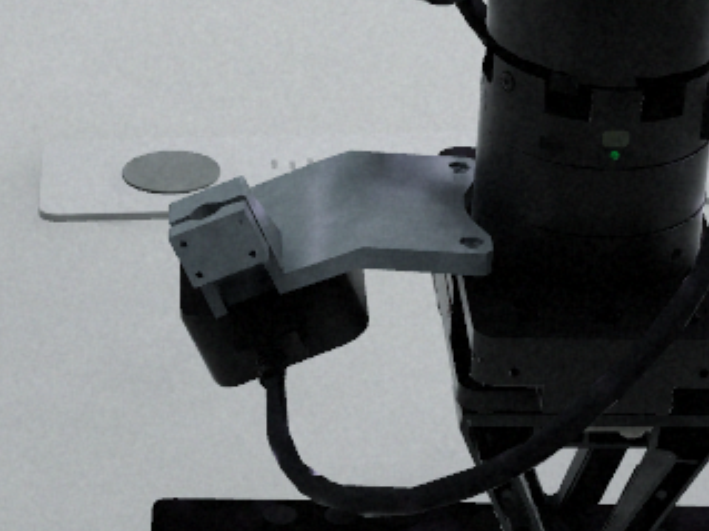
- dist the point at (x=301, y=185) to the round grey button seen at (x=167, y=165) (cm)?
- 30.1cm
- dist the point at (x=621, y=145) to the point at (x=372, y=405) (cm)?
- 22.8cm
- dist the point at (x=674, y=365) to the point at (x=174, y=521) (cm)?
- 15.3cm
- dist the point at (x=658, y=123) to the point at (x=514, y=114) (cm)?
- 3.4cm
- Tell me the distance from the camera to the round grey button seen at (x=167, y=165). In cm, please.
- 106.3cm
